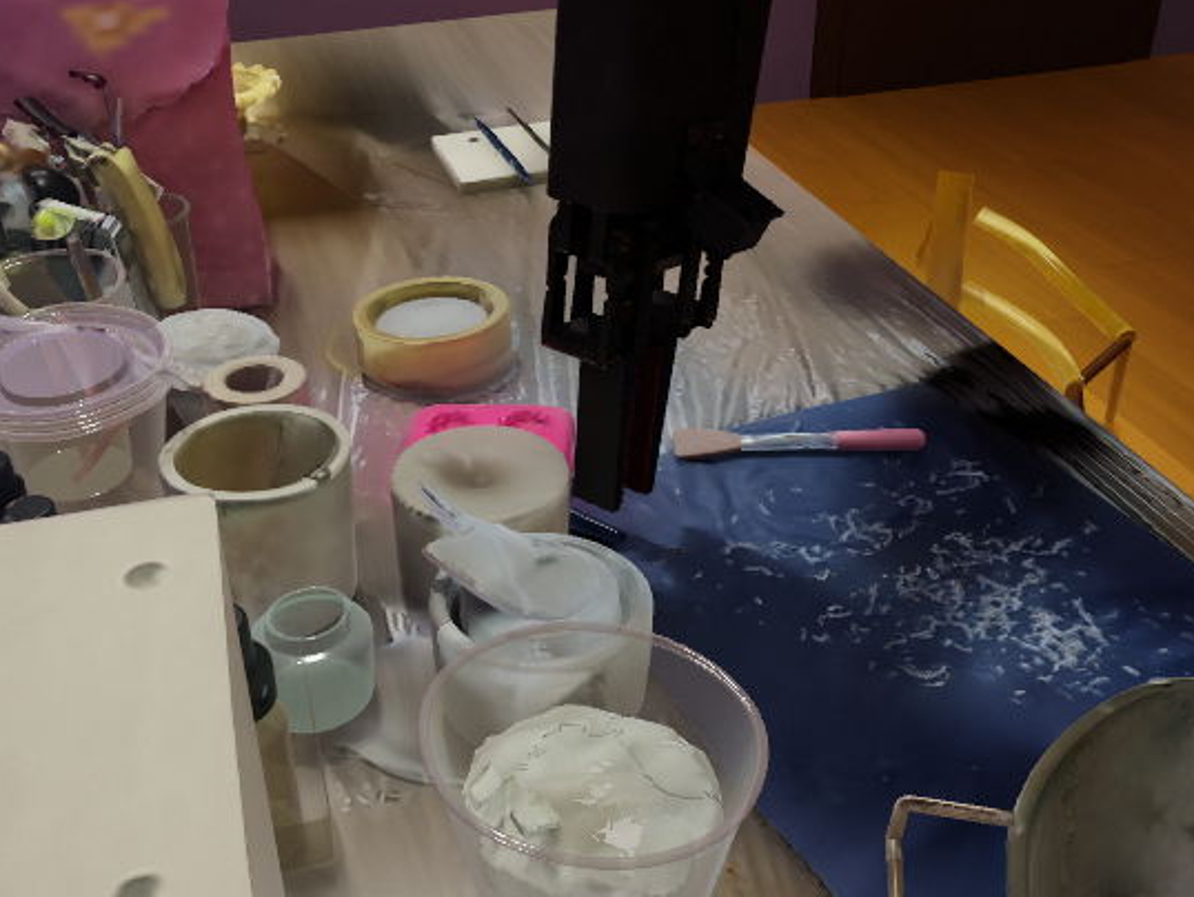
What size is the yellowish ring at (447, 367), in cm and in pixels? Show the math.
True size ~ 8.8 cm
Edge pixels: (355, 342), (512, 327)
Size in pixels = sqrt((512 - 355)**2 + (342 - 327)**2) = 158 px
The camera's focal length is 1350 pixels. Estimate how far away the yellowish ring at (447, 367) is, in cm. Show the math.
Distance from the camera = focal length * true size / size in pixels = 1350 * 8.8 / 158 = 75.2 cm
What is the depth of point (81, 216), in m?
0.62
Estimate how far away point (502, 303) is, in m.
0.77
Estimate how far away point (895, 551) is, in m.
0.60
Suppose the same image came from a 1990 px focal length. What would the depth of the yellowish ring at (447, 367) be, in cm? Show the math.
Distance from the camera = focal length * true size / size in pixels = 1990 * 8.8 / 158 = 110.8 cm
